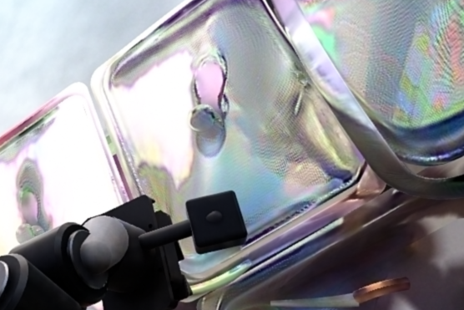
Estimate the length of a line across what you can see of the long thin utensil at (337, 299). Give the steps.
Physical size ≈ 11.5 cm
Opposite edges: (294, 307), (410, 286)
Apparent size = sqrt((410 - 294)^2 + (307 - 286)^2) = 118 px
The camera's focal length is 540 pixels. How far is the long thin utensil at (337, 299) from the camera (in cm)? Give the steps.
Depth = focal length * physical size / apparent size = 540 * 11.5 / 118 = 52.6 cm
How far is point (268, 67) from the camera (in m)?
0.612
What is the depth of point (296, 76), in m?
0.596
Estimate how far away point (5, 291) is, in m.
0.291
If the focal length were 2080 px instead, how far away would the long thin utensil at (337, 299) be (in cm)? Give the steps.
Depth = focal length * physical size / apparent size = 2080 * 11.5 / 118 = 202.7 cm
